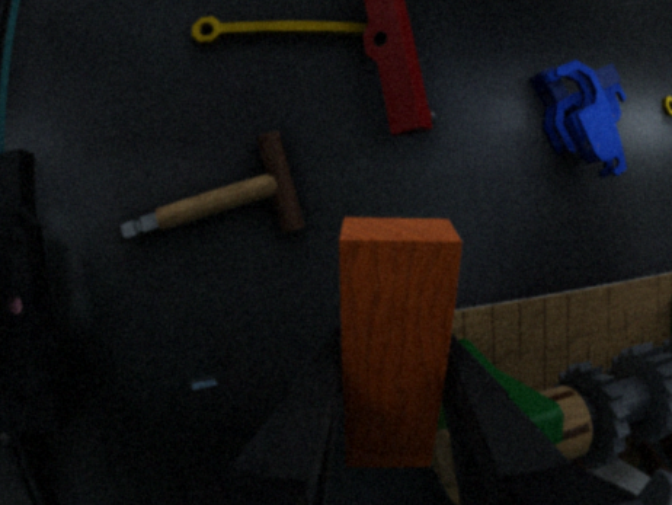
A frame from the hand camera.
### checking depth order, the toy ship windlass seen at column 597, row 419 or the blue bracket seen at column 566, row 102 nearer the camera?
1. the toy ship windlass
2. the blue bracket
1.

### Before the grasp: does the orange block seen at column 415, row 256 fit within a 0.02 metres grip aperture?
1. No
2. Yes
1.

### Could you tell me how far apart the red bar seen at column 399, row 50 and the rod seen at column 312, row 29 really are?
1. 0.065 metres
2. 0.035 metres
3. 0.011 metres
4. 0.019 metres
1.

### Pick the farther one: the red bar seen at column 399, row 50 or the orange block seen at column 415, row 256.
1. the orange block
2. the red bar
2.

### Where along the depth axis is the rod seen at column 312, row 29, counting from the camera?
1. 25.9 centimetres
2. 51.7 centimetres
1.

